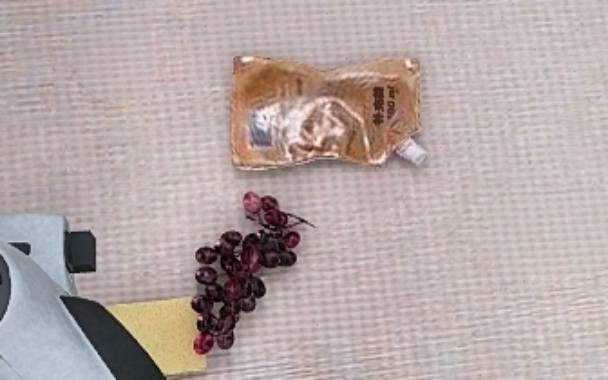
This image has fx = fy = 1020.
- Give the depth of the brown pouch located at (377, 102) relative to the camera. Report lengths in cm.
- 99.2 cm from the camera.
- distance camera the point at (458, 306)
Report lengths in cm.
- Somewhere near 96.0 cm.
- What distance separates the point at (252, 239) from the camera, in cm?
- 94.3 cm.
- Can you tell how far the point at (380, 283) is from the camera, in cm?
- I'd estimate 96.5 cm.
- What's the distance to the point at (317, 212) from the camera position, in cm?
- I'd estimate 98.2 cm.
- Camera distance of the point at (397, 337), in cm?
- Roughly 95.1 cm.
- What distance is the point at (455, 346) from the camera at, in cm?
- Somewhere near 95.0 cm.
